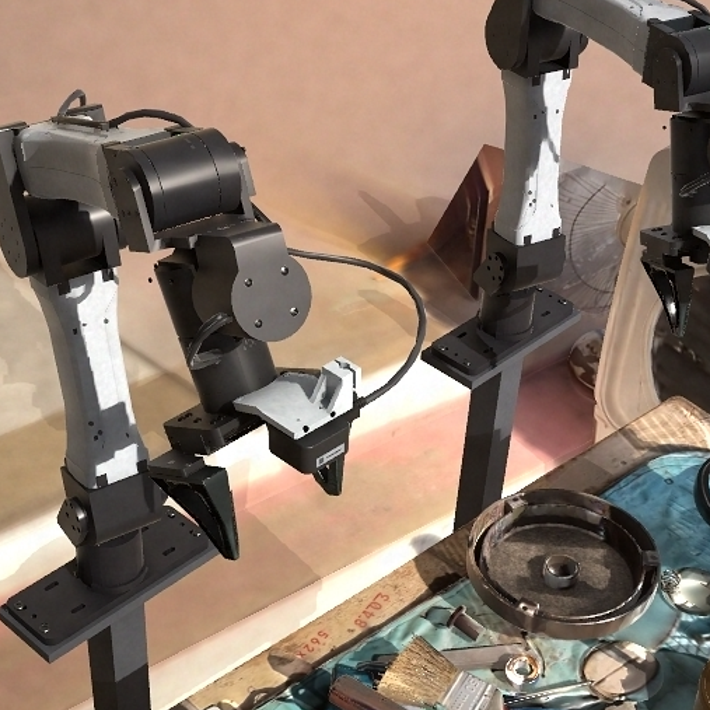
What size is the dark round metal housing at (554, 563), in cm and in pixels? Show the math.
True size ≈ 18.8 cm
Endpoints: (467, 546), (658, 584)
Size in pixels = sqrt((658 - 467)^2 + (584 - 546)^2) = 195 px
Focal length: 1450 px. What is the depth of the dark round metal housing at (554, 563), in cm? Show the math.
Depth = focal length * true size / size in pixels = 1450 * 18.8 / 195 = 139.8 cm
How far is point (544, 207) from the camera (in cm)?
160.3
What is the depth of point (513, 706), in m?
1.326
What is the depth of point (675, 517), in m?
1.538
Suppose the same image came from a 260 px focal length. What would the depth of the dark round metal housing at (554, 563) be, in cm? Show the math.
Depth = focal length * true size / size in pixels = 260 * 18.8 / 195 = 25.1 cm
